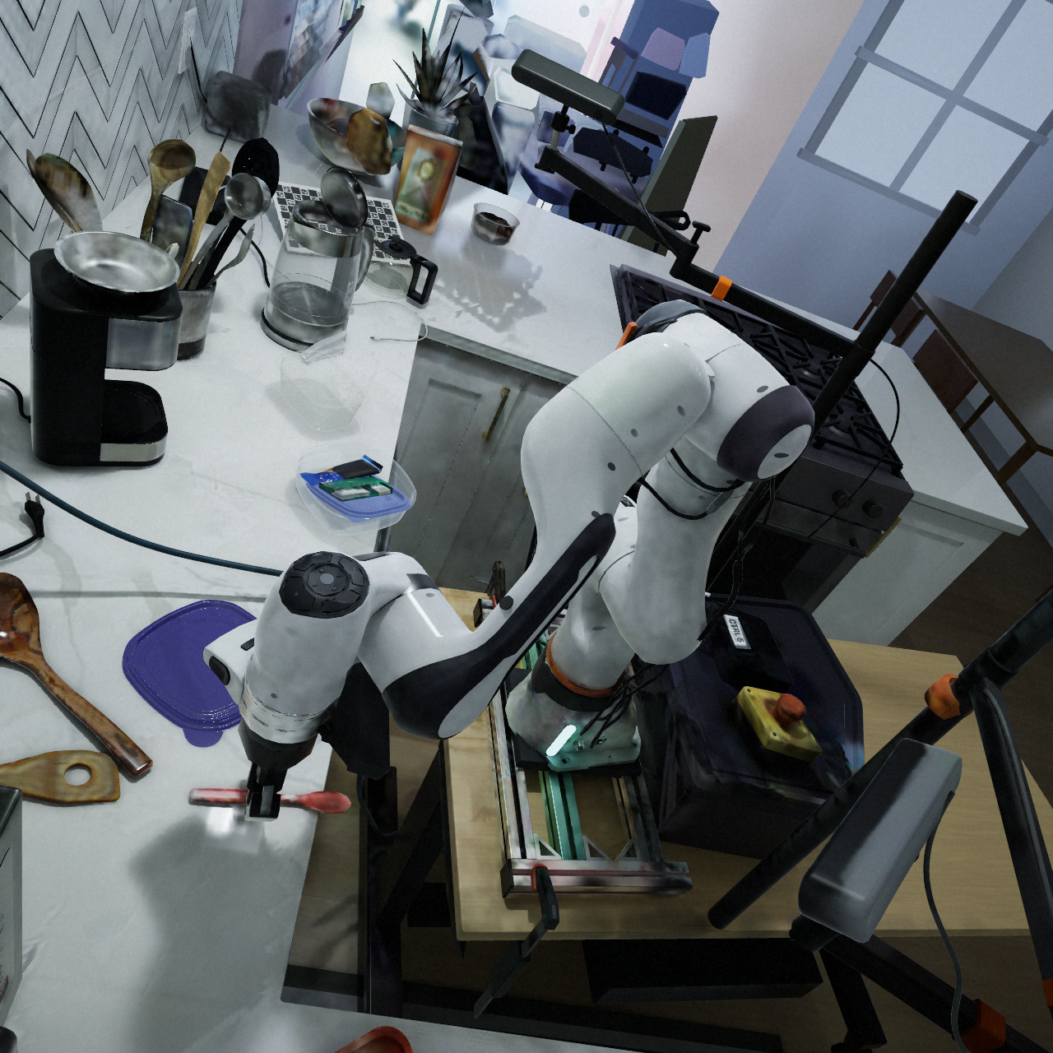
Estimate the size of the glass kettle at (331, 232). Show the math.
True span ≈ 30.4 cm
Edges: (295, 340), (352, 174)
Span in pixels = √((352 - 295)² + (340 - 174)²) = 176 px
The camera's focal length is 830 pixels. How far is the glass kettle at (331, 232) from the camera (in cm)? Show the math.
Depth = focal length · true span / span in pixels = 830 · 30.4 / 176 = 143.4 cm
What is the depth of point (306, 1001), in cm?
159.6
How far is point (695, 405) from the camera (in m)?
0.746
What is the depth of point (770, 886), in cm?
111.0
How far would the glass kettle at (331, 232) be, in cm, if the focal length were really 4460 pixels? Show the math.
Depth = focal length · true span / span in pixels = 4460 · 30.4 / 176 = 770.4 cm
